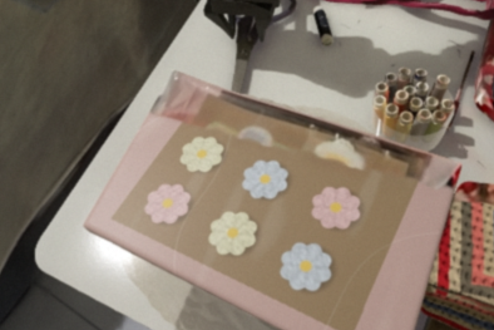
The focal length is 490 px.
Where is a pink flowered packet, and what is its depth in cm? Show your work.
Location: (351, 261)
Opposite edges: (139, 128), (430, 277)
Apparent size = sqrt((430 - 139)^2 + (277 - 128)^2) = 327 px
True size ≈ 25.3 cm
Distance from the camera = focal length * true size / apparent size = 490 * 25.3 / 327 = 37.9 cm
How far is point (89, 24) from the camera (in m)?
0.997
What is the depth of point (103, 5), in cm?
101.1
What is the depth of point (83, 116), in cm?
111.0
